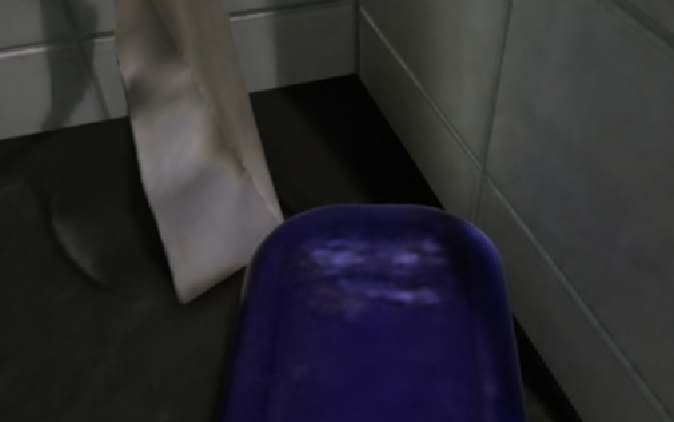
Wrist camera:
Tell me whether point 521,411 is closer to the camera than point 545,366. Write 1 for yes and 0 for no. 1
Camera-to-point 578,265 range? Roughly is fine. 17 centimeters.
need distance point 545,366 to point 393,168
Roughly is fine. 10 centimeters.
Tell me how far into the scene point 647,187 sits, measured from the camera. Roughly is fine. 14 centimeters.
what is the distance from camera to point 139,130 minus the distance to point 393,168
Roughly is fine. -9 centimeters.
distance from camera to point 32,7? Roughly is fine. 26 centimeters.
